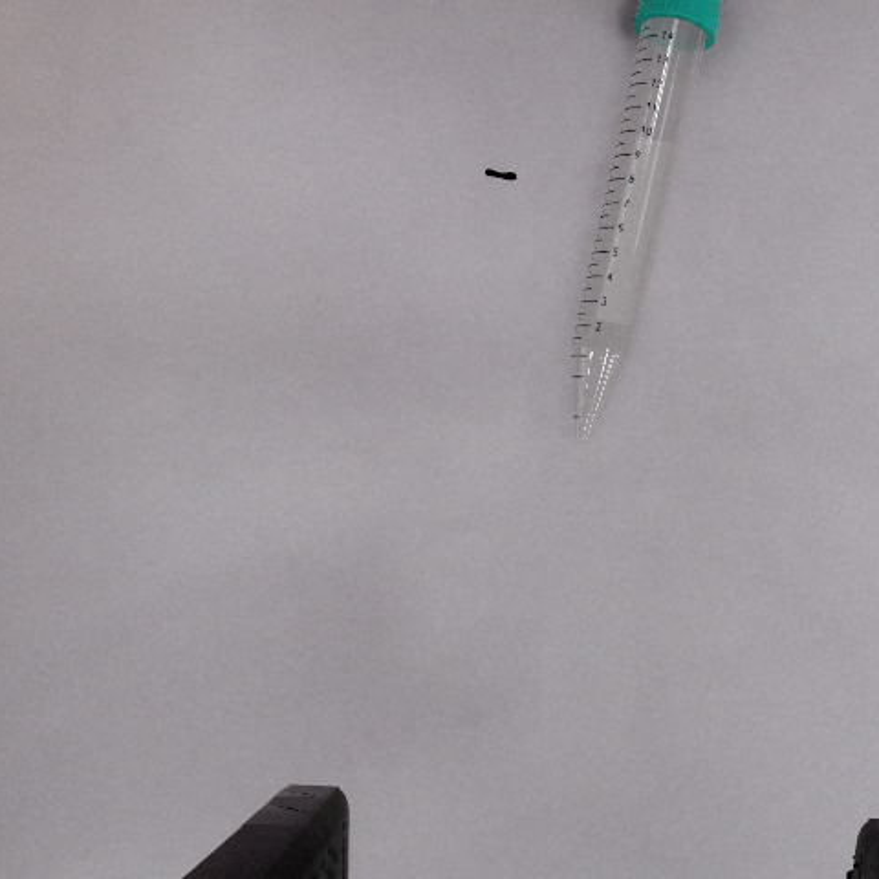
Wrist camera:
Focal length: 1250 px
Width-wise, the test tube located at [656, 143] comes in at 0.6 in.
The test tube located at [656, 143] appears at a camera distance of 12.1 in.
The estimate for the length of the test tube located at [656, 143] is 4.3 in.
